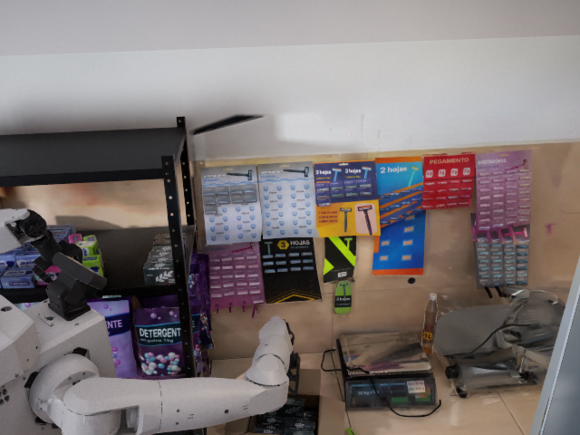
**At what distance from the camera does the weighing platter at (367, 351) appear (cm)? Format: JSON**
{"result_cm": 214}

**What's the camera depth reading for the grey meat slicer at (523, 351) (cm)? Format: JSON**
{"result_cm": 202}

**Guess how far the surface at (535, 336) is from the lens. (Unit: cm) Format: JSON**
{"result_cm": 206}

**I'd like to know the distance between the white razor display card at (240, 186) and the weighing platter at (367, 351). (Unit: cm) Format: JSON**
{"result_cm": 86}

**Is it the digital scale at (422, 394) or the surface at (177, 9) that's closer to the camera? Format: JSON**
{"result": "surface at (177, 9)"}

